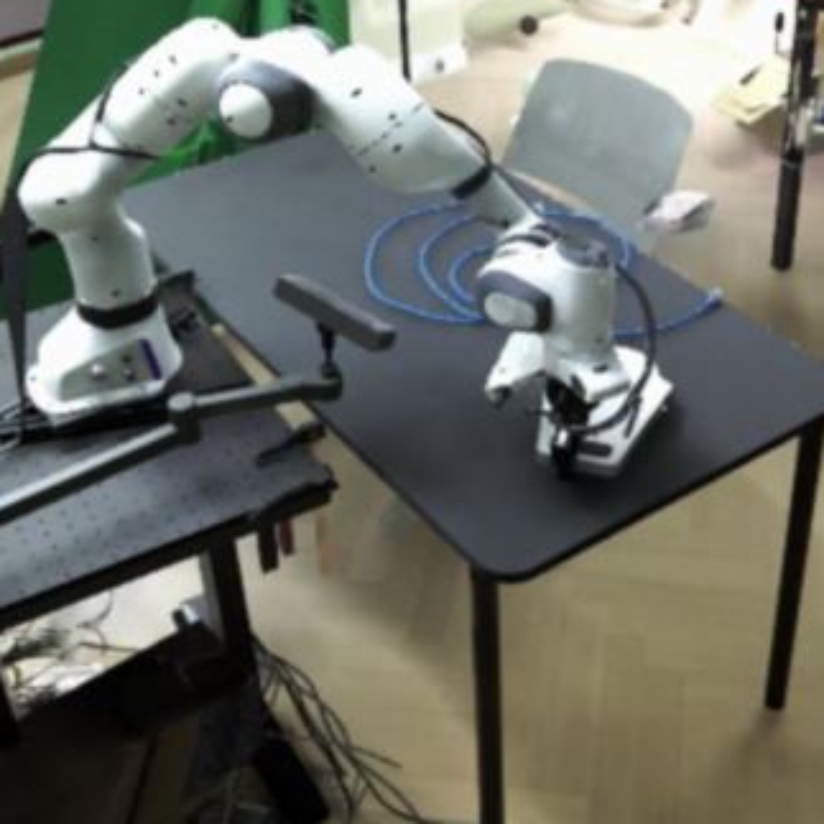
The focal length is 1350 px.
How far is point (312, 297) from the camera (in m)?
1.774
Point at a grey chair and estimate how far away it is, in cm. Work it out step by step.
Pixel: (577, 118)
Edge pixels: (588, 204), (660, 87)
Span in the image = √((660 − 588)² + (204 − 87)²) = 137 px
Actual span ≈ 29.6 cm
Depth = focal length × actual span ÷ span in the image = 1350 × 29.6 ÷ 137 = 291.7 cm
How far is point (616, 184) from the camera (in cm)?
286.5
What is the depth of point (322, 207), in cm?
255.8
